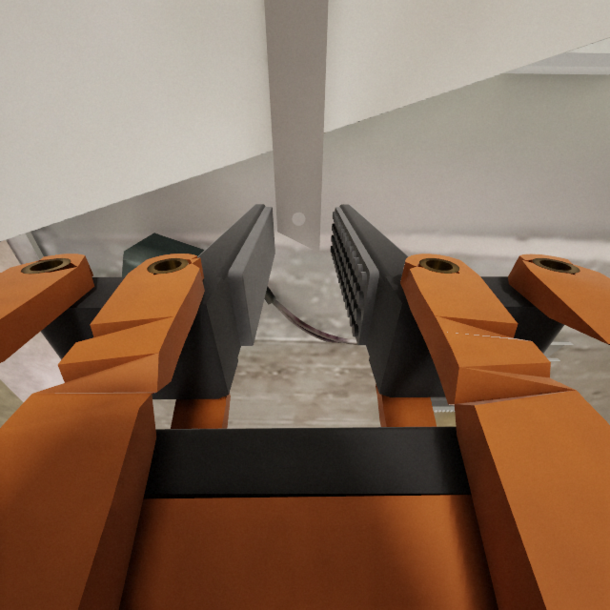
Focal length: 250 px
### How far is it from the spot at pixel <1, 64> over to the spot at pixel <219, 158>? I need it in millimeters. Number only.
65

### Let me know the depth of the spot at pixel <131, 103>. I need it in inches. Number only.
3.2

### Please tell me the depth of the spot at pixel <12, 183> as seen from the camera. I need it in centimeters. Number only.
9.2

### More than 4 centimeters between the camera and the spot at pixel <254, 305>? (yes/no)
yes

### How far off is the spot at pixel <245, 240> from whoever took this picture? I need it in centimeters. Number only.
6.7

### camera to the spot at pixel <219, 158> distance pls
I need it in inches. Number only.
3.5

